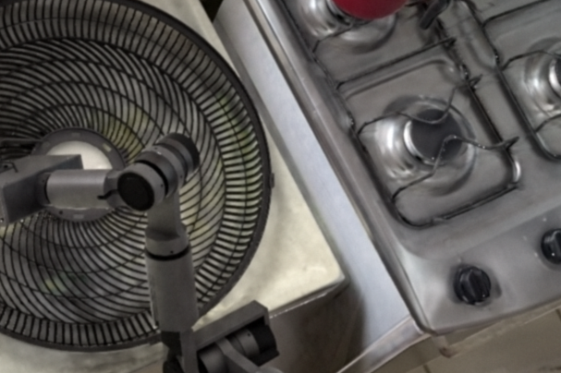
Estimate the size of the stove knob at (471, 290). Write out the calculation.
Real size ≈ 5.3 cm
Endpoints: (471, 265), (471, 305)
Apparent size = 305 - 265 = 40 px
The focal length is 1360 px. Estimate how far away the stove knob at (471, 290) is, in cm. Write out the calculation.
Depth = focal length * real size / apparent size = 1360 * 5.3 / 40 = 180.2 cm
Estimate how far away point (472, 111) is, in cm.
184.8
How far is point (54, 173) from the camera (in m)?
1.478
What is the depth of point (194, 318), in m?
1.534
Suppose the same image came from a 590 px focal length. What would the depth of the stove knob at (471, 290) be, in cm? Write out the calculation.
Depth = focal length * real size / apparent size = 590 * 5.3 / 40 = 78.2 cm
